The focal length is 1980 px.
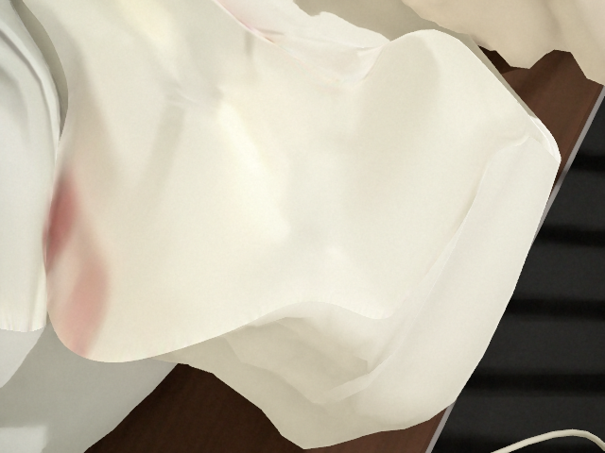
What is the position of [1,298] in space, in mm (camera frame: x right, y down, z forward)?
(-84, 20, 553)

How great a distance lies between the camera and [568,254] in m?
1.048

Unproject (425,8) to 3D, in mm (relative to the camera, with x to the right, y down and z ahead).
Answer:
(46, -80, 732)

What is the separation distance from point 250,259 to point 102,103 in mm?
67

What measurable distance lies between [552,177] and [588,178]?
0.365 m

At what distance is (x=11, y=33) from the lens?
0.601 m

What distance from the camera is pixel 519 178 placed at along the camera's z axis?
26.63 inches

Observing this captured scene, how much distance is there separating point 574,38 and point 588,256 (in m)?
0.350

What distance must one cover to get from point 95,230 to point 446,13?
0.197 m

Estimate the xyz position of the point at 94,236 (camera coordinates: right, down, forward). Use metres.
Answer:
(-0.062, 0.003, 0.592)

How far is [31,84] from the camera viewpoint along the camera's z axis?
1.929 feet

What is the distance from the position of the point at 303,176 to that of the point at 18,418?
0.119m

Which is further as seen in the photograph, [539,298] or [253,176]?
[539,298]

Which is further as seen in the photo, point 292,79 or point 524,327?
point 524,327

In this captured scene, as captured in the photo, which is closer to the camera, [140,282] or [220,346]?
[140,282]

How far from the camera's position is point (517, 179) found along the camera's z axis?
676 millimetres

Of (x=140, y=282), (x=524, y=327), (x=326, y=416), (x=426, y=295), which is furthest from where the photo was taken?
(x=524, y=327)

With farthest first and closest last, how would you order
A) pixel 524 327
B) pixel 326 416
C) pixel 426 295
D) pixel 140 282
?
pixel 524 327 > pixel 326 416 > pixel 426 295 > pixel 140 282

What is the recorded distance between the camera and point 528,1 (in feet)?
2.363

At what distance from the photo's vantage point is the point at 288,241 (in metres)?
0.598

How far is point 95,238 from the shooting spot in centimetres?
59.2

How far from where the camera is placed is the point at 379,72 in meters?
0.657

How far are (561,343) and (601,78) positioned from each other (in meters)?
0.334
